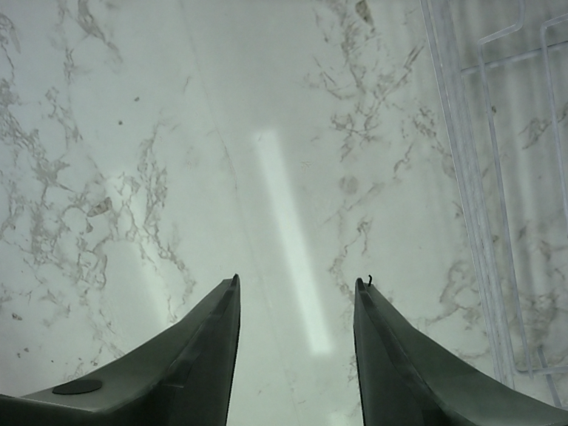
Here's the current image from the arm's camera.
Question: If I'm looking through this camera, how far away is the white dish rack at pixel (x=449, y=61)? Report lengths in centimeters. Digits only.
Answer: 20.5

Question: Tell me the depth offset from the surface at (x=151, y=393) to the surface at (x=95, y=183). Report lengths in centimeters. Digits only.
Answer: 29.5

Question: How far from the camera would you say the surface at (x=129, y=52) is? Report lengths in centimeters. Digits only.
Answer: 33.0

Question: Tell me the distance between the white dish rack at pixel (x=449, y=61) and the surface at (x=129, y=52). Report lengths in centimeters. Digits only.
Answer: 22.1

